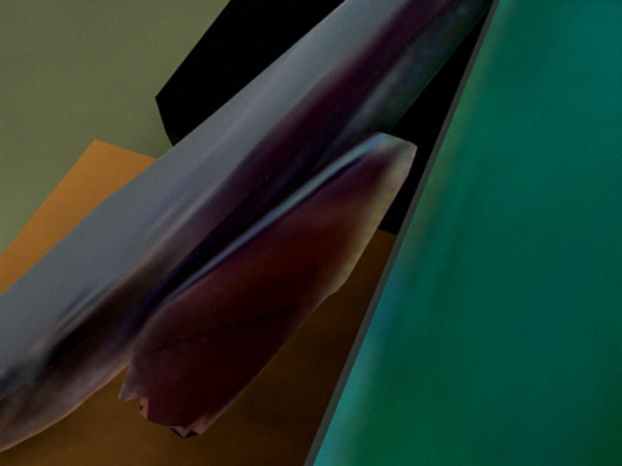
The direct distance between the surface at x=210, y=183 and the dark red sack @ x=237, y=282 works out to 5.1 centimeters.
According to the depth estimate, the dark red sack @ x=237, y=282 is 20.8 centimeters from the camera.
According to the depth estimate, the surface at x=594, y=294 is 11.5 centimeters from the camera.
